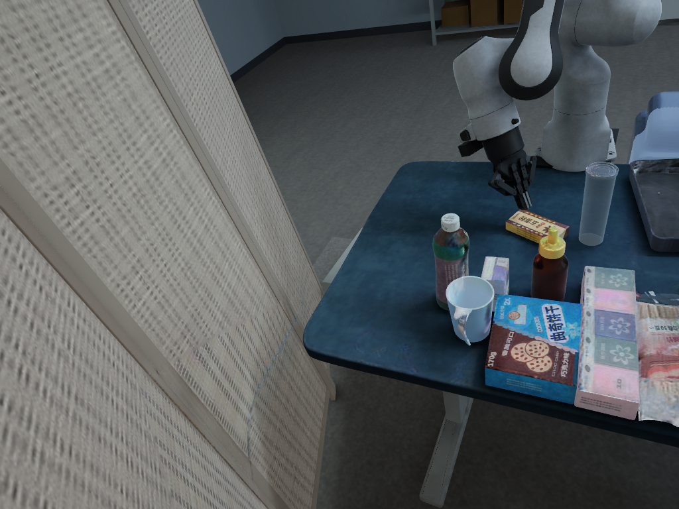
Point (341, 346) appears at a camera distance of 872 millimetres.
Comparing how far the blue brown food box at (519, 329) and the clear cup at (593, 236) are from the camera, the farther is the clear cup.
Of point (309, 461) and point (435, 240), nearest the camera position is point (435, 240).
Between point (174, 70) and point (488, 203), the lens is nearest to point (174, 70).
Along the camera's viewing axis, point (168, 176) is 775 millimetres out.
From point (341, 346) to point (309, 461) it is 641 millimetres.
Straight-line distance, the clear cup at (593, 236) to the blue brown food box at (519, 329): 297 millimetres.
